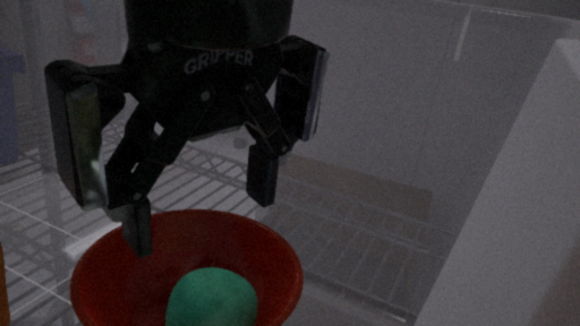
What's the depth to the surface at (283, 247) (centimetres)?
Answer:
Approx. 35.0 centimeters
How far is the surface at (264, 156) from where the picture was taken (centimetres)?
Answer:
Approx. 26.7 centimeters
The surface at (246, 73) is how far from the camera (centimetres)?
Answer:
Approx. 21.7 centimeters
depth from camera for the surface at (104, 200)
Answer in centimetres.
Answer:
Approx. 19.4 centimeters
